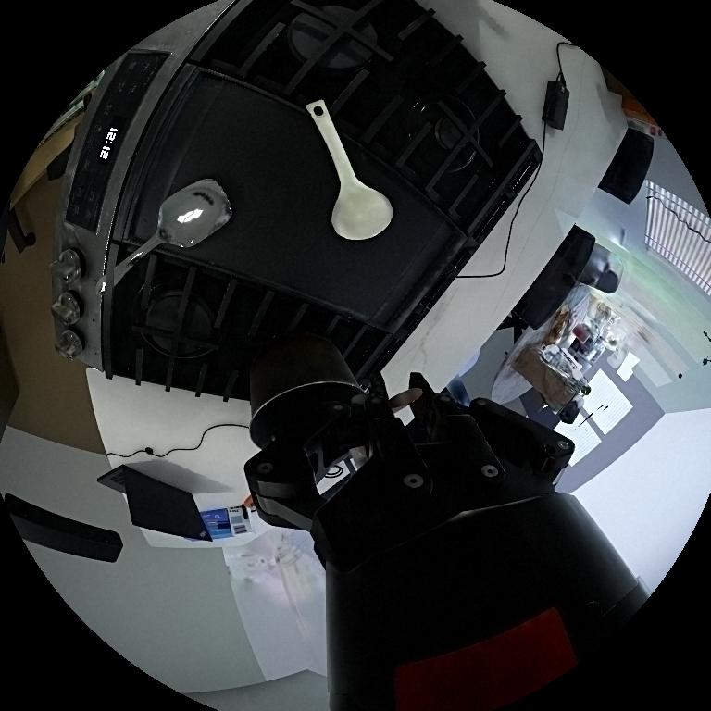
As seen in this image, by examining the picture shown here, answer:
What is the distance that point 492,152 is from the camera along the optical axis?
0.339 metres

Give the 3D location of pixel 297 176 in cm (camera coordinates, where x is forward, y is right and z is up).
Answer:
(26.2, -7.0, 21.8)

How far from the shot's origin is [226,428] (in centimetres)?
56.0

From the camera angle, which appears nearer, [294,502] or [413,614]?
[413,614]

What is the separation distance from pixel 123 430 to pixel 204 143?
2.018ft

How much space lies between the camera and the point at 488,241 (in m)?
0.464

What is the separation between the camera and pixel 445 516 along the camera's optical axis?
0.201ft

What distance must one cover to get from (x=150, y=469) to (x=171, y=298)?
597mm

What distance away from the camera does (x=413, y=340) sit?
0.588 metres

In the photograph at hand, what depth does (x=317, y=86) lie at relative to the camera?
0.211 meters

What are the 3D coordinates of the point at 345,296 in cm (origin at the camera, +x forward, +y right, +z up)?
(41.1, -1.5, 9.4)

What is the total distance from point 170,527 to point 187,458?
21.9 centimetres

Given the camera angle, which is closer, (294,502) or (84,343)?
(294,502)

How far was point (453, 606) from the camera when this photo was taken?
23mm

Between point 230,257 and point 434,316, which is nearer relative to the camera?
point 230,257

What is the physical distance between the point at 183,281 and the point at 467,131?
48.6 cm

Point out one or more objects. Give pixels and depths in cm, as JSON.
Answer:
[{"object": "range knob", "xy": [68, 317], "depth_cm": 21.4}, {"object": "ladle", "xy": [354, 206], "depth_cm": 31.2}, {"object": "silver serving spoon", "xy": [195, 205], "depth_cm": 23.2}, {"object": "stove grate", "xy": [511, 124], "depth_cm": 26.4}, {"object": "open laptop", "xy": [169, 517], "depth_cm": 52.3}]

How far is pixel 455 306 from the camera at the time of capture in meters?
0.564
